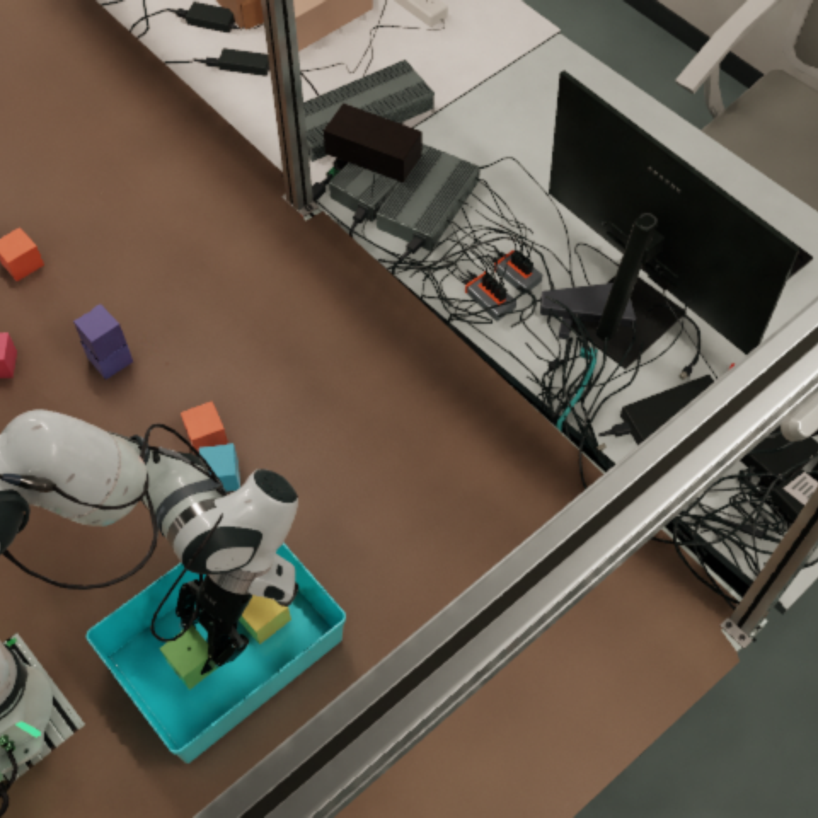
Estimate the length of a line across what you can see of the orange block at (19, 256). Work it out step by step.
Physical size ≈ 8.3 cm
Opposite edges: (7, 235), (30, 273)
Apparent size = √((30 − 7)² + (273 − 235)²) = 44 px
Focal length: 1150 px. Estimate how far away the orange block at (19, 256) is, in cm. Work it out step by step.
Depth = focal length × physical size ÷ apparent size = 1150 × 8.3 ÷ 44 = 216.9 cm
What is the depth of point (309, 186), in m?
2.285
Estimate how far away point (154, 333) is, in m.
2.165
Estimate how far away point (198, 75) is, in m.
2.530
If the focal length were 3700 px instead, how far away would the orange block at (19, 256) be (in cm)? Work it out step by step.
Depth = focal length × physical size ÷ apparent size = 3700 × 8.3 ÷ 44 = 698.0 cm
